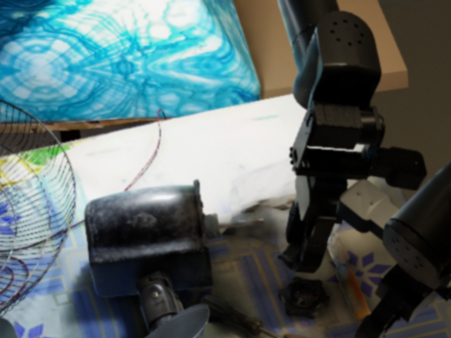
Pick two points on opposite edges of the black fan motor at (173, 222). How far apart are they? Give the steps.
Real span ≈ 14.1 cm
Opposite edges: (169, 185), (182, 289)
Span in the image = √((182 − 169)² + (289 − 185)²) = 105 px
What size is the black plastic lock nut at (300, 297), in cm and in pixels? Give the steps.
Real span ≈ 7.1 cm
Opposite edges: (278, 294), (330, 301)
Span in the image = √((330 − 278)² + (301 − 294)²) = 52 px
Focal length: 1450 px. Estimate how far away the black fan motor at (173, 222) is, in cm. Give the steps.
Depth = focal length × real span / span in the image = 1450 × 14.1 / 105 = 194.7 cm
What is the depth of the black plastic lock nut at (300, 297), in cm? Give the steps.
Depth = focal length × real span / span in the image = 1450 × 7.1 / 52 = 198.0 cm
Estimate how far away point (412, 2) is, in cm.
350.6
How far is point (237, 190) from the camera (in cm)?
212.4
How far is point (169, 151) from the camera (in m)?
2.185
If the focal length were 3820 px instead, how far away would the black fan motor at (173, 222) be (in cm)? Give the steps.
Depth = focal length × real span / span in the image = 3820 × 14.1 / 105 = 513.0 cm
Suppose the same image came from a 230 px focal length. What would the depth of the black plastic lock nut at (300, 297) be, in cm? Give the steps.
Depth = focal length × real span / span in the image = 230 × 7.1 / 52 = 31.4 cm
